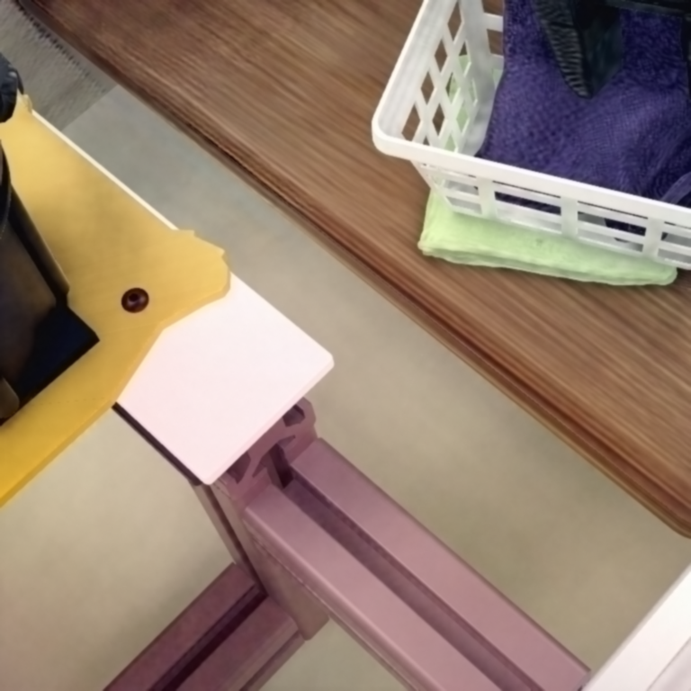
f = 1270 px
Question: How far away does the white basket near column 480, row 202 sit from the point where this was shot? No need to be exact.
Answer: 49 centimeters

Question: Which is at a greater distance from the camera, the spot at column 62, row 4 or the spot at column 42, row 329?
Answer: the spot at column 62, row 4

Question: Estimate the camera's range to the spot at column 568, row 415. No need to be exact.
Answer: 48 centimeters

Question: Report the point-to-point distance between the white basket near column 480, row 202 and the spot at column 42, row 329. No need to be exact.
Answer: 19 centimeters

